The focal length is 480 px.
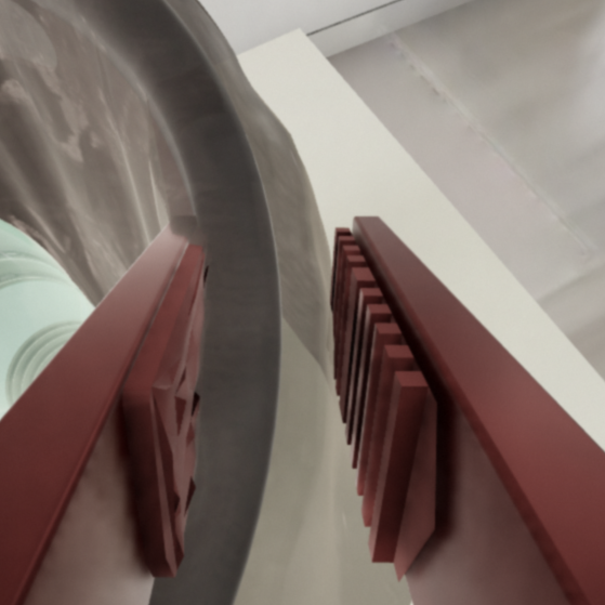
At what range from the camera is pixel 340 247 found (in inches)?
2.64

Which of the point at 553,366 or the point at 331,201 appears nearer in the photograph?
the point at 553,366

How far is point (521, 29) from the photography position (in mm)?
1574

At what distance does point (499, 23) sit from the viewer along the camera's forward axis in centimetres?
158.1

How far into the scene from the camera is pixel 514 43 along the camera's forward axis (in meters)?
1.549

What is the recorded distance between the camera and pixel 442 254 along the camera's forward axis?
358 millimetres

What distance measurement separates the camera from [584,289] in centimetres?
123.7

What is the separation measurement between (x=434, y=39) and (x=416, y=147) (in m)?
0.412

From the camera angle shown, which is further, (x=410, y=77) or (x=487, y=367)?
(x=410, y=77)

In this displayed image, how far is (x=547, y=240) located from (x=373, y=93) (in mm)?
629

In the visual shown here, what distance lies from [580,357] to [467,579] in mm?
348

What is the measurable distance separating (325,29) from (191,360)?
1.557m

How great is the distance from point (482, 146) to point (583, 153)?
0.271 m

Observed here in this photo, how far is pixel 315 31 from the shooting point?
55.16 inches

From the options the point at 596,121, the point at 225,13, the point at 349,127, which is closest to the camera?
the point at 349,127

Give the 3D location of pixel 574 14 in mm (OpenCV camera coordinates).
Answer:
(825, -878, 1608)

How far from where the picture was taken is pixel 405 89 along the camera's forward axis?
146.0 cm

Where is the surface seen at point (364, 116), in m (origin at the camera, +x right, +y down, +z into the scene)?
(0.048, -0.149, 0.404)

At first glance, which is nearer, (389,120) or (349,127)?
(349,127)

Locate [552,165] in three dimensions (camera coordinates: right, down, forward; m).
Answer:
(0.665, -0.365, 1.379)

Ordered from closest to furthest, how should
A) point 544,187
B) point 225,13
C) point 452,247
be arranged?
point 452,247 < point 225,13 < point 544,187

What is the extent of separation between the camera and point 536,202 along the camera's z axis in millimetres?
1329
